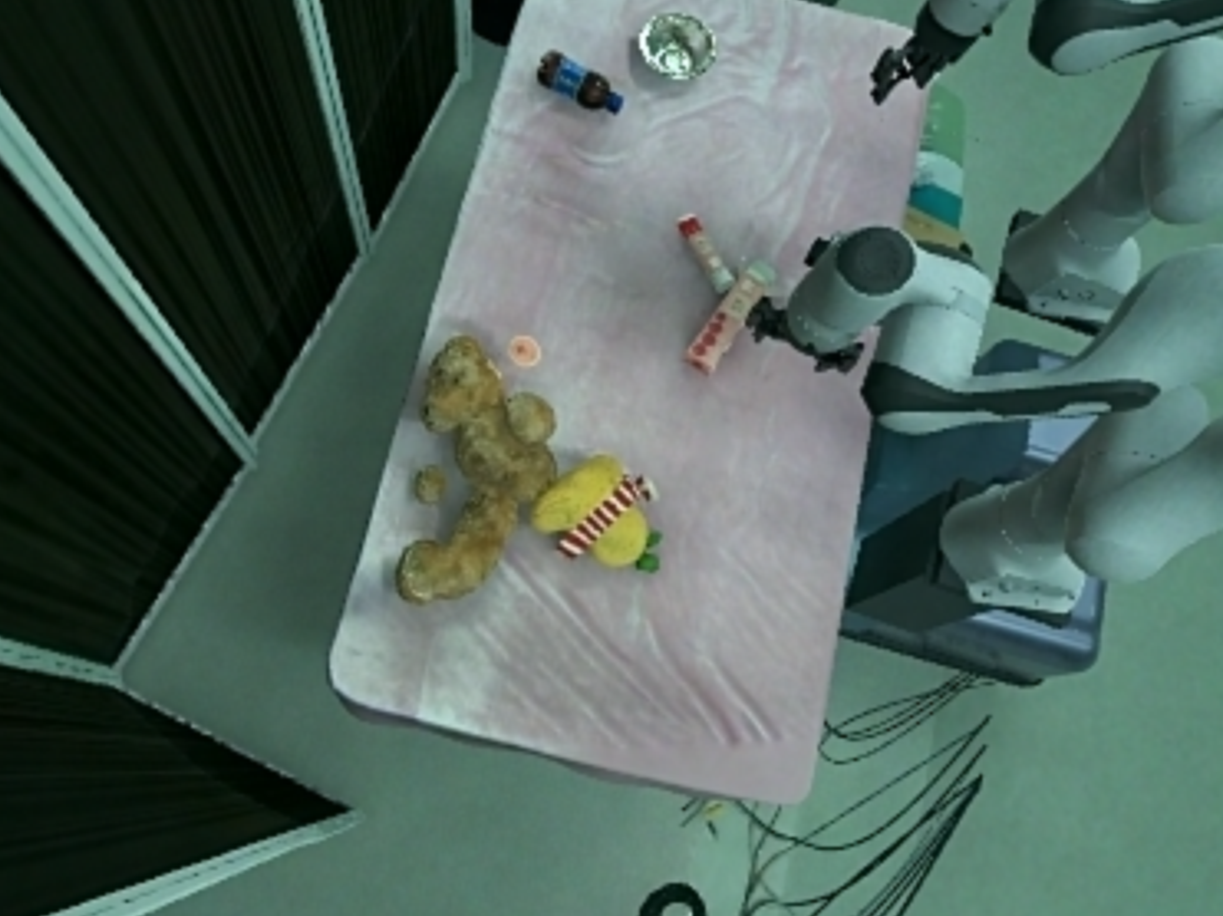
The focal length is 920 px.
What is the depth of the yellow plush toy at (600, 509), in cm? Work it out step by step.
Real size ≈ 15.2 cm
Edges: (534, 501), (642, 515)
Size in pixels = √((642 − 534)² + (515 − 501)²) = 109 px
Depth = focal length × real size ÷ size in pixels = 920 × 15.2 ÷ 109 = 128.3 cm
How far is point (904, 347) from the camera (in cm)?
90.2
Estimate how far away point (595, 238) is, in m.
1.484
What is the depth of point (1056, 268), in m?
1.423
